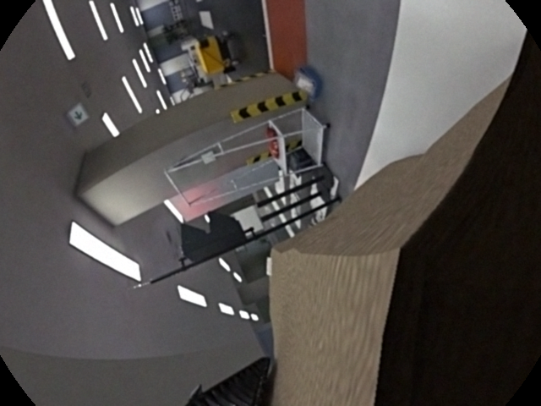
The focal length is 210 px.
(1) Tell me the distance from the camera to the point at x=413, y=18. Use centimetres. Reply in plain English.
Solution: It's roughly 15.1 centimetres from the lens.
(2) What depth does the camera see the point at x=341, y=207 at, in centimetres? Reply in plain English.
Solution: It's roughly 27.0 centimetres from the lens.
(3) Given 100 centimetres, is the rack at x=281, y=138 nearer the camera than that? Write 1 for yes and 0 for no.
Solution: 0
